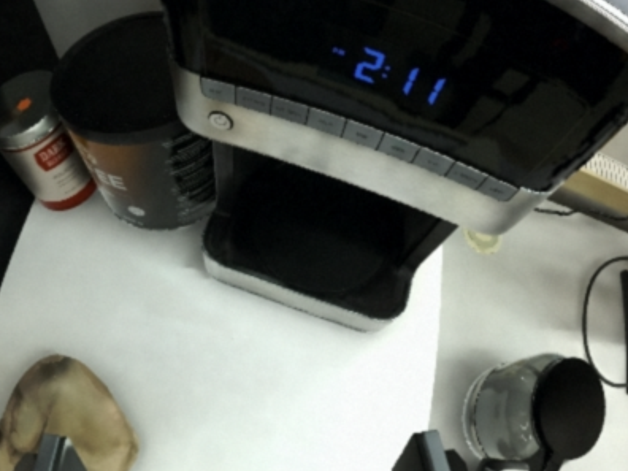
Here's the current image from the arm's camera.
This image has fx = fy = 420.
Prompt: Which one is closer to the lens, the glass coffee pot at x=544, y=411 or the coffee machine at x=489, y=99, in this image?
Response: coffee machine

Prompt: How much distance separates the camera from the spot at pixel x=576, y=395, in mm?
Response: 395

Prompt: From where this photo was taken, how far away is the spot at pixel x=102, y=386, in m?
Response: 0.318

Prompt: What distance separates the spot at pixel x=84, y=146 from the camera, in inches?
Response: 11.8

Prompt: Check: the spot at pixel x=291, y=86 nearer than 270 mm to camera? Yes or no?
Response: yes

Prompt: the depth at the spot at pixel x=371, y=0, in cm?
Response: 11.9

